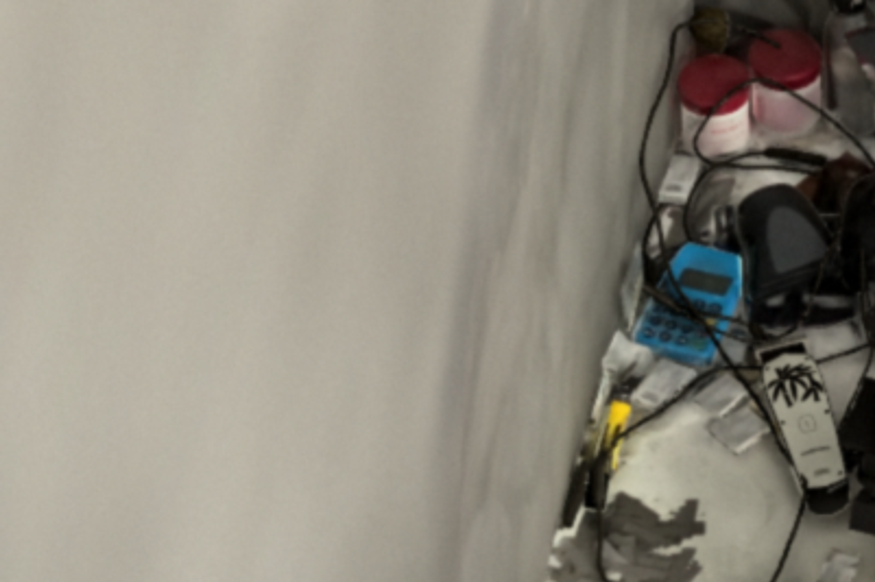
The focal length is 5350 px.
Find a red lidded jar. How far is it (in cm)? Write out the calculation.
Position in the image: (766, 62)
Edge pixels: (753, 43), (820, 74)
Size in pixels = √((820 − 753)² + (74 − 43)²) = 74 px
Actual size ≈ 5.9 cm
Distance = focal length × actual size ÷ size in pixels = 5350 × 5.9 ÷ 74 = 426.6 cm
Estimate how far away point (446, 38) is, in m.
3.275
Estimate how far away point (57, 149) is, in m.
2.527
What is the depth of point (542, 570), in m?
3.806
